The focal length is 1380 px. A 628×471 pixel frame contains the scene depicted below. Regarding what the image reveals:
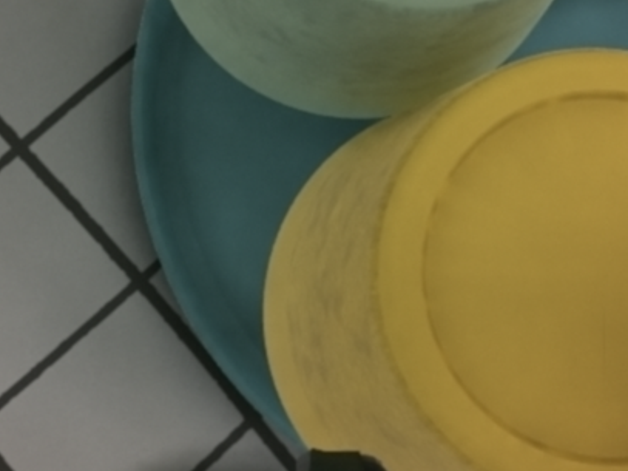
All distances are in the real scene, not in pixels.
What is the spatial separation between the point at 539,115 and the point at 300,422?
8.5 centimetres

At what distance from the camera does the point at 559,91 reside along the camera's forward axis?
6.54 inches

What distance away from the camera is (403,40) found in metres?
0.19

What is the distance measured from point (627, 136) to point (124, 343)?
156mm

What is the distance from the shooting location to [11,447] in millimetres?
293

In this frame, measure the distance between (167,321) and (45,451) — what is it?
0.124 feet

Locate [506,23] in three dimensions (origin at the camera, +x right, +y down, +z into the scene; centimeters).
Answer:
(2.7, -2.9, 19.3)

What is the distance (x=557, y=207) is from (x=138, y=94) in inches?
5.73

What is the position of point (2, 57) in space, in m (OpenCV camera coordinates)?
(-0.069, -0.039, 0.302)

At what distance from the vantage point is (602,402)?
163mm

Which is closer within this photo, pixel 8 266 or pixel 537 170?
pixel 537 170

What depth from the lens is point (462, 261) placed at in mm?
164

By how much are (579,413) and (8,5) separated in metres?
0.19

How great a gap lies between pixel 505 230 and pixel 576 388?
0.02 meters

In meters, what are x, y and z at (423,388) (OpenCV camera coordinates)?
(0.013, 0.018, 0.161)

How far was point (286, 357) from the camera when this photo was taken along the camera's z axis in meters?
0.22

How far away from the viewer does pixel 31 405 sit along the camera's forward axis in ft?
0.97

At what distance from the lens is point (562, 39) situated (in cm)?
31.1

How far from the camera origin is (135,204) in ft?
0.99

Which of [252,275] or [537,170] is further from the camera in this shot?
[252,275]
